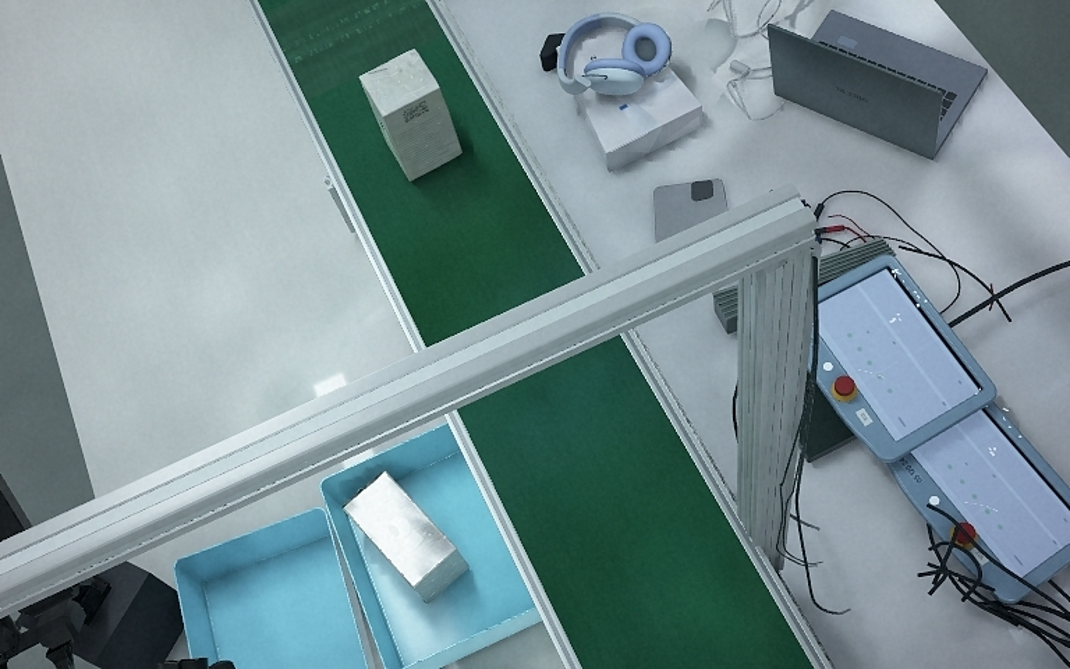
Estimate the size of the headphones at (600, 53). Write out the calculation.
True span ≈ 20.6 cm
Opposite edges: (558, 53), (672, 53)
Apparent span = 672 − 558 = 114 px
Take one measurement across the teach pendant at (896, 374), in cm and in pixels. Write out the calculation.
True span ≈ 29.8 cm
Opposite edges: (826, 283), (941, 432)
Apparent span = √((941 − 826)² + (432 − 283)²) = 188 px
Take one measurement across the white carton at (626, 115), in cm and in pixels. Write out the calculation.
True span ≈ 18.9 cm
Opposite edges: (591, 134), (686, 86)
Apparent span = √((686 − 591)² + (134 − 86)²) = 106 px
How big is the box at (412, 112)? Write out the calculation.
True span ≈ 18.6 cm
Opposite edges: (387, 62), (438, 165)
Apparent span = √((438 − 387)² + (165 − 62)²) = 115 px
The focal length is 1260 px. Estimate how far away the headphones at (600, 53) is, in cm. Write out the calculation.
Depth = focal length × true span / apparent span = 1260 × 20.6 / 114 = 227.7 cm
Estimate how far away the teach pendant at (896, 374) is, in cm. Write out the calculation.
Depth = focal length × true span / apparent span = 1260 × 29.8 / 188 = 199.7 cm
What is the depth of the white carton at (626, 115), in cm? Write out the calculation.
Depth = focal length × true span / apparent span = 1260 × 18.9 / 106 = 224.7 cm
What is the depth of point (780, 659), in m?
1.57
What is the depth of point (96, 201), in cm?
229.3
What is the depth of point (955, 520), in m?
1.78
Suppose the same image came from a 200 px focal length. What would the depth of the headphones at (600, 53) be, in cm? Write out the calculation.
Depth = focal length × true span / apparent span = 200 × 20.6 / 114 = 36.1 cm
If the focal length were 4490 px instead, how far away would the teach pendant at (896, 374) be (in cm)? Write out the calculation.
Depth = focal length × true span / apparent span = 4490 × 29.8 / 188 = 711.7 cm
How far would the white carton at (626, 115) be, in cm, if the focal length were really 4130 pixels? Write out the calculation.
Depth = focal length × true span / apparent span = 4130 × 18.9 / 106 = 736.4 cm
